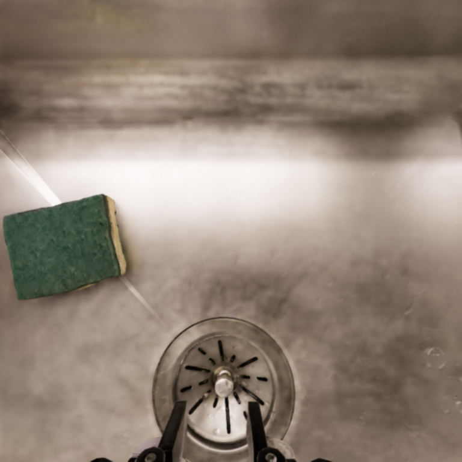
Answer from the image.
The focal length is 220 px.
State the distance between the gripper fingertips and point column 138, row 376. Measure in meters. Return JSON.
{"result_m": 0.082}
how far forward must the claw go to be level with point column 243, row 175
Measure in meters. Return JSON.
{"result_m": 0.044}
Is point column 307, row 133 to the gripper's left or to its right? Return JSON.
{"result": "right"}
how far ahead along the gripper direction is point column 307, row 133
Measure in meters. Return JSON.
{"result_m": 0.042}
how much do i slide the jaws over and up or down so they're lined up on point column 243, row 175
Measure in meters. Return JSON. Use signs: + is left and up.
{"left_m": -0.020, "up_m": 0.172}
